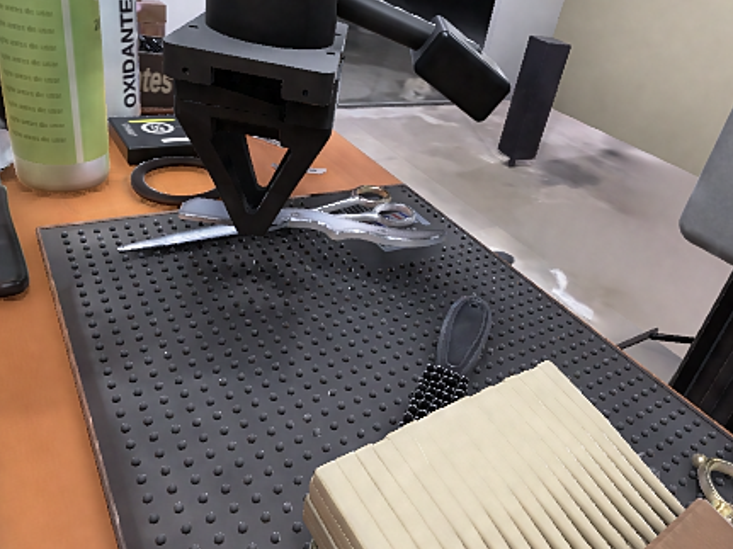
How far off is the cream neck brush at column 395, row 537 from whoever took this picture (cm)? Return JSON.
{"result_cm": 15.2}

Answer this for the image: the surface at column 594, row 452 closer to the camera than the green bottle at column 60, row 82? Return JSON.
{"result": true}

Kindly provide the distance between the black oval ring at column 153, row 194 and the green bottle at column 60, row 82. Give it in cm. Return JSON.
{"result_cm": 8.2}

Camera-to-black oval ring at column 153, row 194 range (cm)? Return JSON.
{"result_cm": 36.6}

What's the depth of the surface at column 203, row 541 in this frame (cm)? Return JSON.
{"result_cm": 19.4}

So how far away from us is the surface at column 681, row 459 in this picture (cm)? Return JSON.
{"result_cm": 25.1}

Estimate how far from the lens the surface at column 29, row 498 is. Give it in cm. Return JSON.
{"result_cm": 20.2}

